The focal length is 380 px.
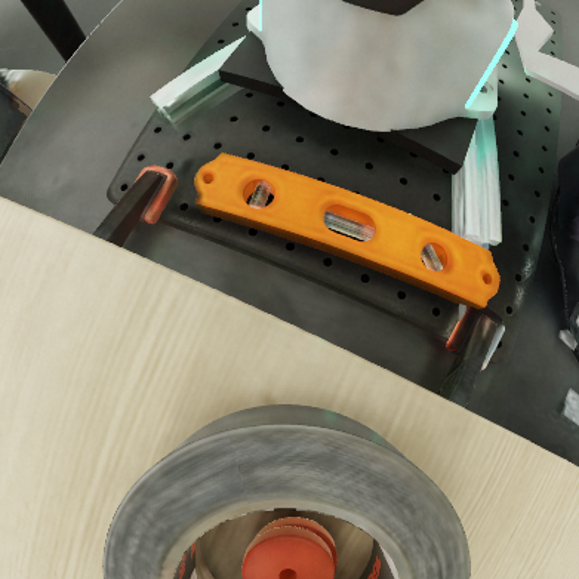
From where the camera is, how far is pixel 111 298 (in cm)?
15.4

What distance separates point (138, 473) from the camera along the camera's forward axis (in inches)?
5.52

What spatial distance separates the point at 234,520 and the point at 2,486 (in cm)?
12.9

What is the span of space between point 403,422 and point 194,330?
0.095m

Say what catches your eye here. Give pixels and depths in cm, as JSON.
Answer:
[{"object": "spirit level", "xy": [381, 249], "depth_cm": 21.8}]

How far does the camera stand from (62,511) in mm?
135

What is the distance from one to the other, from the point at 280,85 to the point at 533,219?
0.667 ft

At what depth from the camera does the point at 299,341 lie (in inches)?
5.94

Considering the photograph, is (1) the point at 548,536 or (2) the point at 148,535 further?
(1) the point at 548,536

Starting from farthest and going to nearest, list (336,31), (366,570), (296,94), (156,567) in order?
1. (296,94)
2. (336,31)
3. (366,570)
4. (156,567)

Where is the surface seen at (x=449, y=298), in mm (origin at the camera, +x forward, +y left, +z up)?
(225, -101, -3)

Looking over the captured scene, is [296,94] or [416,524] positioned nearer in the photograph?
[416,524]

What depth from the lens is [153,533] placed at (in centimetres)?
9.2

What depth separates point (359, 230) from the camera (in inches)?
8.77

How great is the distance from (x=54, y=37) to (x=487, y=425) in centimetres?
47.8

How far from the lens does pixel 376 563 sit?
0.122 m

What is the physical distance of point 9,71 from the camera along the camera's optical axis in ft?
1.601

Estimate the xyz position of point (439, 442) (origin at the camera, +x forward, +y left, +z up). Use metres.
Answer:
(0.143, -0.065, -0.063)
